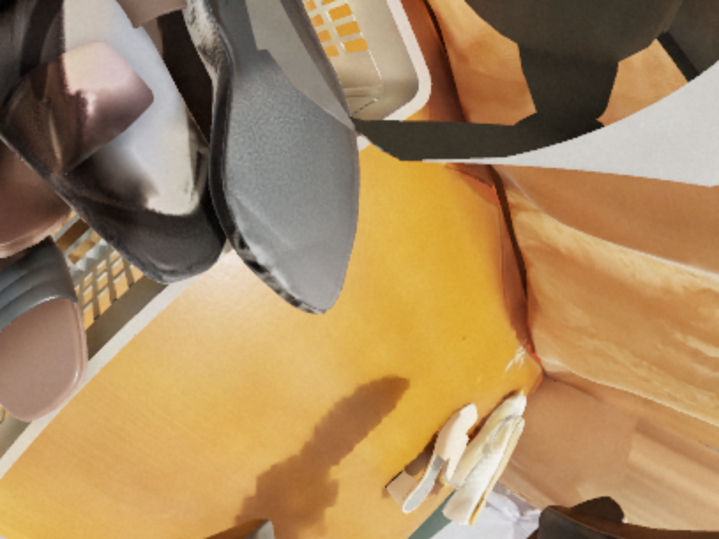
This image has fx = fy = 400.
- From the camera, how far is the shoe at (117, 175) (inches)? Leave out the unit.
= 6.4
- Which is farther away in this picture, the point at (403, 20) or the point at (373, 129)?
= point at (403, 20)
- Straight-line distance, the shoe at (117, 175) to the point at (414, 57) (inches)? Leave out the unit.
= 7.8
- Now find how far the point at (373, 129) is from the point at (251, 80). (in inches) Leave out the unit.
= 7.4
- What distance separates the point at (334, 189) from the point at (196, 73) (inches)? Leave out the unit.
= 5.2
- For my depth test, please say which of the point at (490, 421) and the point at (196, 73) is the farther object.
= point at (490, 421)
